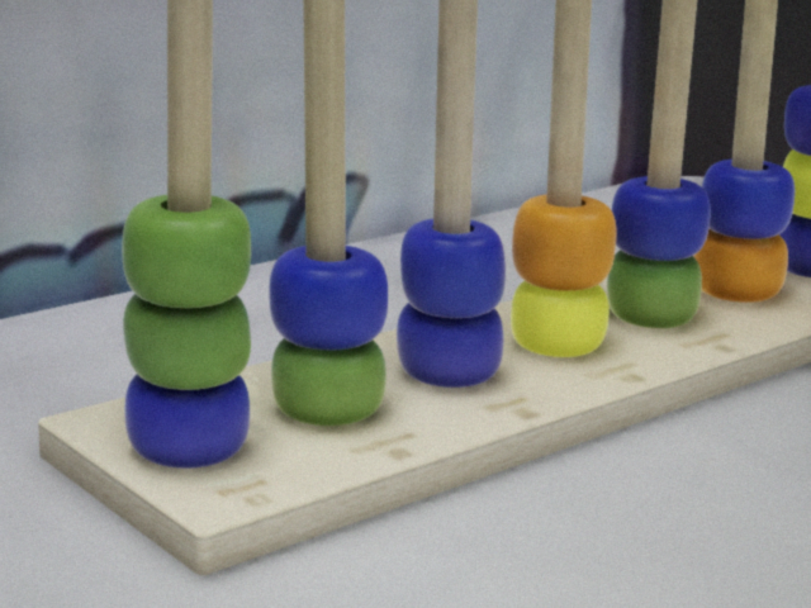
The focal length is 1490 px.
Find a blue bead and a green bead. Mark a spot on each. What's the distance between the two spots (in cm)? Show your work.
Blue bead: at (763, 210), depth ~ 45.0 cm
Green bead: at (295, 374), depth ~ 35.5 cm
Gap across the image ~ 14.1 cm
Depth gap = 45.0 - 35.5 = 9.5 cm
Straight-line distance = sqrt(gap across the image**2 + depth gap**2) = sqrt(14.1**2 + 9.5**2) = 17.0 cm
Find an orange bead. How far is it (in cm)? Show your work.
Location: (574, 240)
Edge pixels: (511, 243), (615, 243)
Apparent size = 615 - 511 = 104 px
Real size ~ 2.8 cm
Distance = focal length * real size / apparent size = 1490 * 2.8 / 104 = 40.1 cm
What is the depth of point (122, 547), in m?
0.32
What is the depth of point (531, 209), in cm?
40.4
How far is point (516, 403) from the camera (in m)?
0.38
